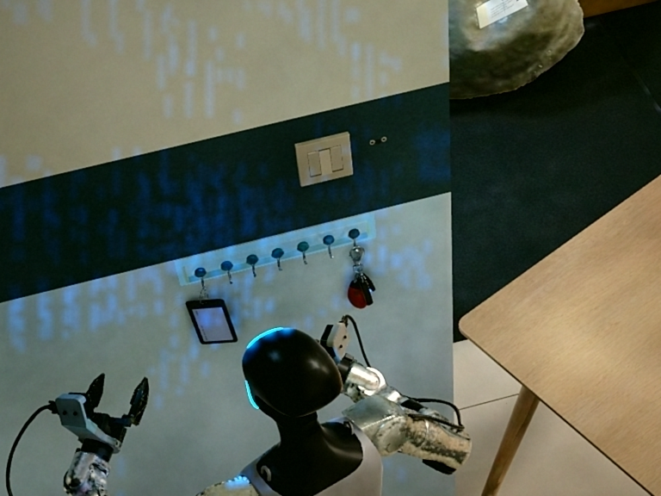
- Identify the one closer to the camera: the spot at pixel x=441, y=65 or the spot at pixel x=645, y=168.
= spot at pixel x=441, y=65
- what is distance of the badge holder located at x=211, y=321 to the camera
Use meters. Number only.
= 2.26
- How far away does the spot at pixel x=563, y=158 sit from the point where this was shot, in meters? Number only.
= 3.77
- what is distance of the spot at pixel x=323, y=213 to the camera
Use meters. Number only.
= 2.17
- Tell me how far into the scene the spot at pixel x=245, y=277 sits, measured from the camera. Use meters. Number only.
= 2.23
